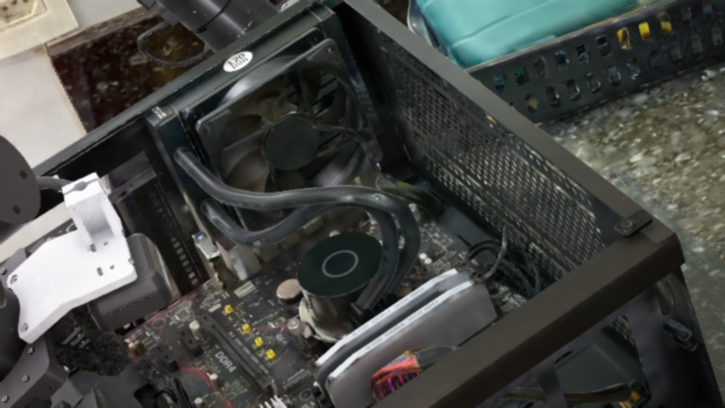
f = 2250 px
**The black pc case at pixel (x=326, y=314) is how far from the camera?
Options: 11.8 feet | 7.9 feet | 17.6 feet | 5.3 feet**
5.3 feet

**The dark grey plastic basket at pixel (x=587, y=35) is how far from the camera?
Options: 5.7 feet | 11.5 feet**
5.7 feet

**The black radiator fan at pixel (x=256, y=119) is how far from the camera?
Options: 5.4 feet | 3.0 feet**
5.4 feet

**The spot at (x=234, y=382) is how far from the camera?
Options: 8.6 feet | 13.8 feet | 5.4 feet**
5.4 feet

